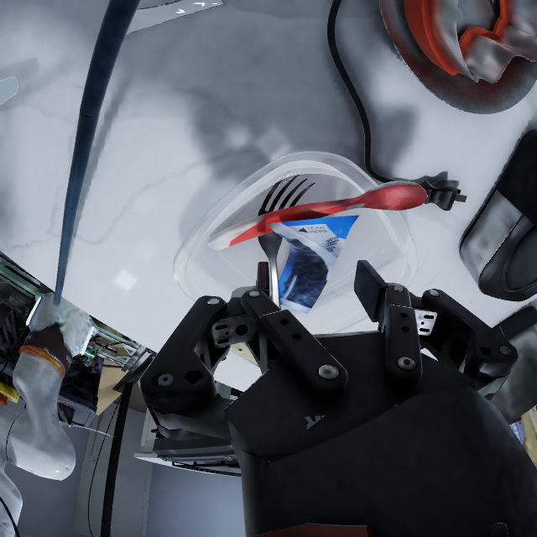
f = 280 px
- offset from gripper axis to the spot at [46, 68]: 18.5 cm left and 15.5 cm up
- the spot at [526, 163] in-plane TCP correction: 18.4 cm right and 9.1 cm up
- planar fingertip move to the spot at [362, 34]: 3.0 cm right and 15.3 cm up
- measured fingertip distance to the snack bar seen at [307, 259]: 4.2 cm
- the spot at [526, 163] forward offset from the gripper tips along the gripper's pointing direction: 0.9 cm
